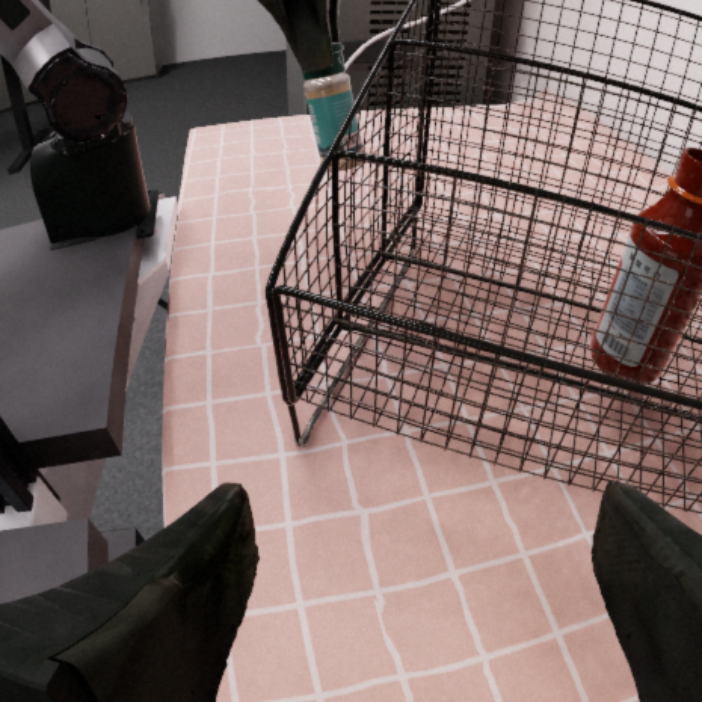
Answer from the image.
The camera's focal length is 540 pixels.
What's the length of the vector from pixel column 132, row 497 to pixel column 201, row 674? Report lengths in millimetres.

~1179 millimetres

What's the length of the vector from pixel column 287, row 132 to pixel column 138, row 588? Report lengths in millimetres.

~680 millimetres

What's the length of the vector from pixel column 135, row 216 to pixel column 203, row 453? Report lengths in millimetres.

~227 millimetres

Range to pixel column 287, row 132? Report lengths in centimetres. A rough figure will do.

~67 centimetres

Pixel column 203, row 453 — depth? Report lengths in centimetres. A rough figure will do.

~31 centimetres

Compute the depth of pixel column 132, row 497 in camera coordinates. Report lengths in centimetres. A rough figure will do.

~113 centimetres

